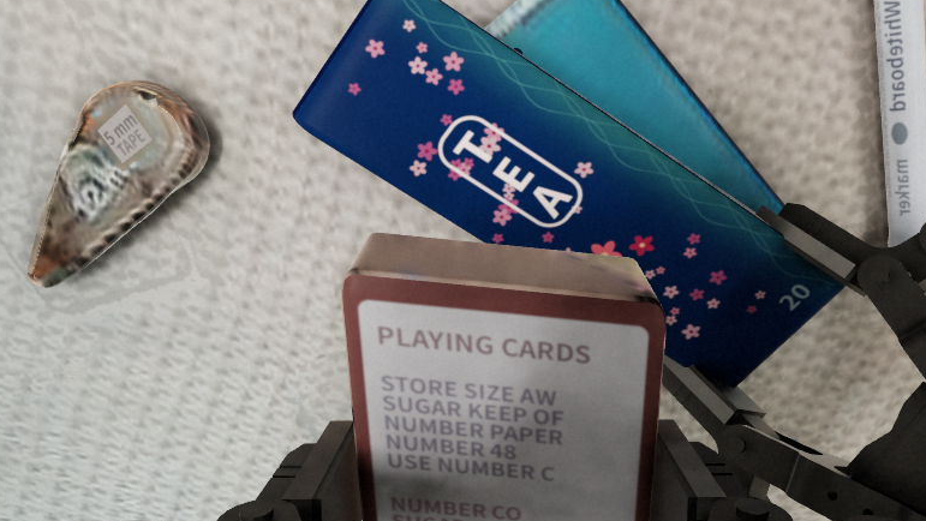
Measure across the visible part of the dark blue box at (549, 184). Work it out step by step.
Real size ~ 16.8 cm
Endpoints: (338, 42), (784, 342)
Size in the image = sqrt((784 - 338)**2 + (342 - 42)**2) = 538 px
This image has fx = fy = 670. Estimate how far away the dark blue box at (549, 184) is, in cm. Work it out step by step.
Depth = focal length * real size / size in the image = 670 * 16.8 / 538 = 20.9 cm
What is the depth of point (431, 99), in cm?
19.2
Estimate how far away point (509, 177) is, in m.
0.199
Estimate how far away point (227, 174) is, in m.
0.238
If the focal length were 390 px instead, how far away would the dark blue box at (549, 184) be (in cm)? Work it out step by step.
Depth = focal length * real size / size in the image = 390 * 16.8 / 538 = 12.2 cm
